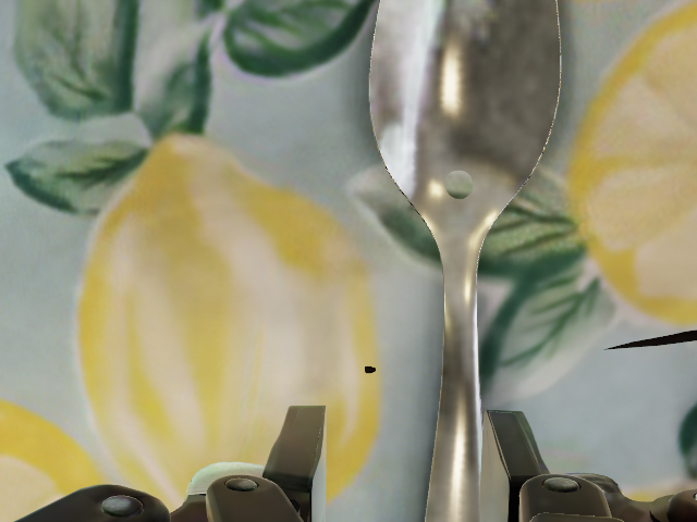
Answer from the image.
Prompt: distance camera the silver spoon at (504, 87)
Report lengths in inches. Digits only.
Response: 7.7

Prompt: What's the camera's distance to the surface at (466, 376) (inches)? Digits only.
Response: 7.8

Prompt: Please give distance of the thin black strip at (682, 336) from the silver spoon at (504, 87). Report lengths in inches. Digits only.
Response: 2.6

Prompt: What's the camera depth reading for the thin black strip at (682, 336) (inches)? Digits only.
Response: 8.2

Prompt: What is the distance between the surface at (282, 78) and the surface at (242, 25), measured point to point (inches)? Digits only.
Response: 0.5

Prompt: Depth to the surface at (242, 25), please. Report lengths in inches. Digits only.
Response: 7.9

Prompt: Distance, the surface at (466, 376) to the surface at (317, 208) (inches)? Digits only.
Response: 1.8

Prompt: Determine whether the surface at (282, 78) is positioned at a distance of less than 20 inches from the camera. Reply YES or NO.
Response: YES

